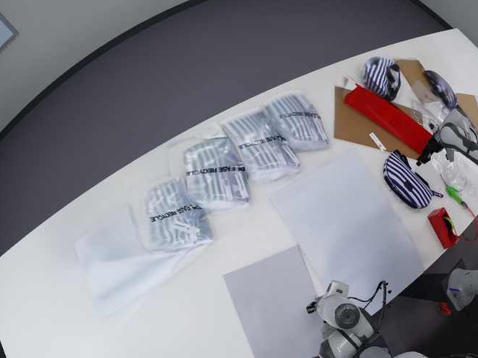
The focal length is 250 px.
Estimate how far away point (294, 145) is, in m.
1.059
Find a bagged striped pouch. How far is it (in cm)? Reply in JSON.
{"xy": [222, 188], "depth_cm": 101.3}
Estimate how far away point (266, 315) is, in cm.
91.8
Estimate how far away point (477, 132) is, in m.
0.899
